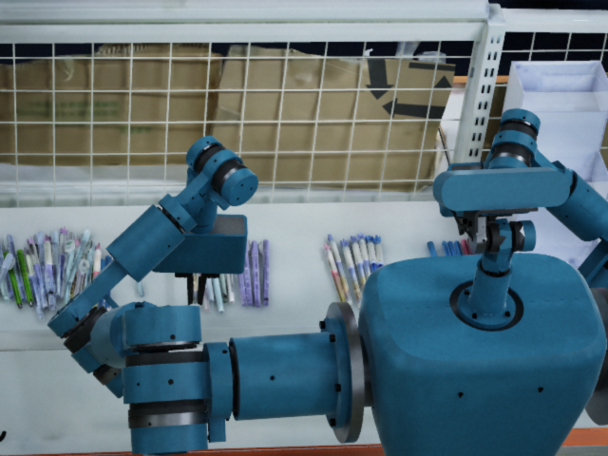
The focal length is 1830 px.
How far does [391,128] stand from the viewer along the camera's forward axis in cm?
305.7

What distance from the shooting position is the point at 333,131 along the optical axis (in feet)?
9.988

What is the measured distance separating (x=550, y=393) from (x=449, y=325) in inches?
5.87

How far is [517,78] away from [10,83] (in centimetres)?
80.6

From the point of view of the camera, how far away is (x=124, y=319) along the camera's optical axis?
2239 mm

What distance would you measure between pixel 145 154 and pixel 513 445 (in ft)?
3.245

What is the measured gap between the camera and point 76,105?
9.686ft

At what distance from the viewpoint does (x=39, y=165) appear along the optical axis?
119.15 inches

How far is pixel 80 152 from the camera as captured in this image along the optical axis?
301.8cm

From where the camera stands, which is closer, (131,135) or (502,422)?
(502,422)

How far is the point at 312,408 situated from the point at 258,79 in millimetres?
850

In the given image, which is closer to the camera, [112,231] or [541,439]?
[541,439]

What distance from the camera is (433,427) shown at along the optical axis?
2.229 meters

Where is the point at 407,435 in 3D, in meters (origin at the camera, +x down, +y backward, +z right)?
(0.254, -2.243, 0.126)

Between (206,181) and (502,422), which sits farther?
(206,181)

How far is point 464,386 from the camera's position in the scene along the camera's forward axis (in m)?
2.185

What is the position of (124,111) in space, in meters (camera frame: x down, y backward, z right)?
(-0.189, -2.973, -0.290)
